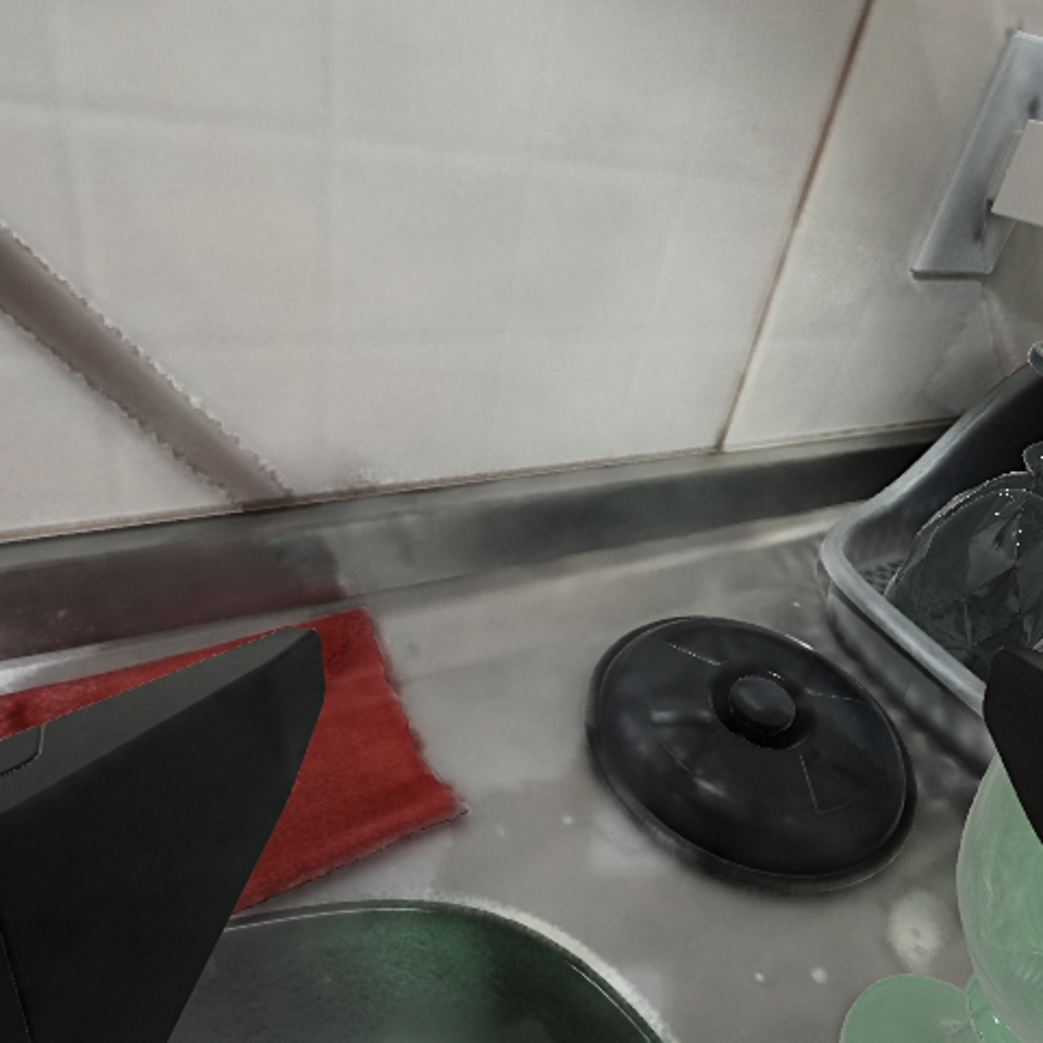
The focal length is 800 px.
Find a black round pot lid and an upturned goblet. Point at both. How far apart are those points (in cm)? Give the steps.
Black round pot lid: at (750, 763), depth ≈ 30.9 cm
Upturned goblet: at (1000, 559), depth ≈ 37.0 cm
Difference in the image plane ≈ 14.8 cm
Depth difference = 37.0 - 30.9 = 6.1 cm
Distance = √(difference in the image plane² + depth difference²) = √(14.8² + 6.1²) = 16.0 cm
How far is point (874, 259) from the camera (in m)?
0.416
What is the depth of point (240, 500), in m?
0.311
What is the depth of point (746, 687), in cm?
33.9
